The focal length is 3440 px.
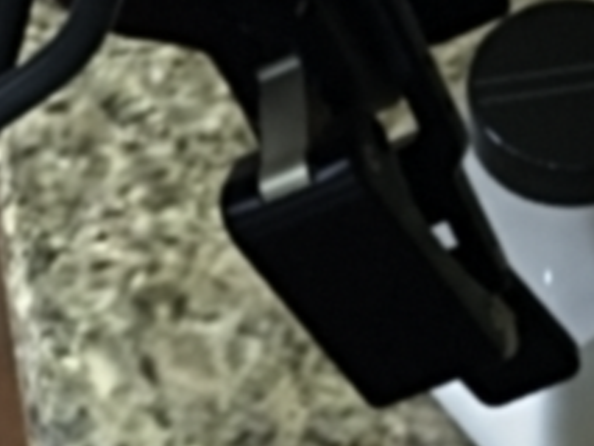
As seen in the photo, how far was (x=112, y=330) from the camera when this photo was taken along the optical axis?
1058 millimetres

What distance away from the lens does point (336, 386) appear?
104.2cm

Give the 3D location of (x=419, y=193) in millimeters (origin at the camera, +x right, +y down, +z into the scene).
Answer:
(23, -5, 638)

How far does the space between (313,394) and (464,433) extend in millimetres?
48

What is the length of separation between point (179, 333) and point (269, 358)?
2.9 cm

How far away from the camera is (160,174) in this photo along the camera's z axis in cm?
108.7

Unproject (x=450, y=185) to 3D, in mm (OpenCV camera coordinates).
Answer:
(28, -7, 626)

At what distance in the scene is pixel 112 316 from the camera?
1060 mm

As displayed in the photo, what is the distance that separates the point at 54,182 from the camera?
108.8cm

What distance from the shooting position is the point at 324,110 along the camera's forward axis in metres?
0.606

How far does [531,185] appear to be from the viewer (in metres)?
0.899

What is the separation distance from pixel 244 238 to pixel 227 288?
0.476m

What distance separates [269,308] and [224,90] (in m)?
0.082

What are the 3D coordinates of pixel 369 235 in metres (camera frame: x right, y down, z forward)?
(0.012, 0.002, 0.588)

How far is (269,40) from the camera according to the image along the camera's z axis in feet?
1.960

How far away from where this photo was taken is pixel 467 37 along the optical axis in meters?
1.106
